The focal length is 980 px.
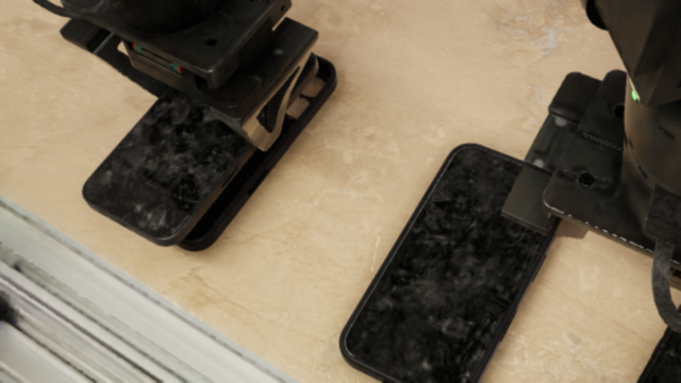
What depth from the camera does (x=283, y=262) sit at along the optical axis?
558 mm

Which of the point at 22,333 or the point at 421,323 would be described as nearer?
the point at 421,323

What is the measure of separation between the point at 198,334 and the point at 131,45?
17.5 centimetres

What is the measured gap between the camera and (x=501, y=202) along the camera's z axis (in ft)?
1.797

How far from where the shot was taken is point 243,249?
1.857 ft

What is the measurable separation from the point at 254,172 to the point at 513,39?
0.190 metres

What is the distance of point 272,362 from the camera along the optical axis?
526 millimetres

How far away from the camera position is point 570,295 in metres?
0.527

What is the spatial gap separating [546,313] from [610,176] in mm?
164

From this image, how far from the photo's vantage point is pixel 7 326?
0.558 m

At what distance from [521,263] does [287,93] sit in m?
0.156

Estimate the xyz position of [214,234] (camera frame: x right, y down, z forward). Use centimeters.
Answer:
(-7.2, 2.5, 56.2)

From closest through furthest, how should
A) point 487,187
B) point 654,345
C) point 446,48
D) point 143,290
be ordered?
point 654,345 → point 487,187 → point 143,290 → point 446,48

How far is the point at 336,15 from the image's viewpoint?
2.153 ft

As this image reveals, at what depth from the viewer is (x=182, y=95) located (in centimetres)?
57.1

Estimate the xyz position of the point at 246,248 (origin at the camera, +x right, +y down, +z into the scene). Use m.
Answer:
(-0.055, 0.033, 0.566)

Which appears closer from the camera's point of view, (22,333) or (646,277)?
(646,277)
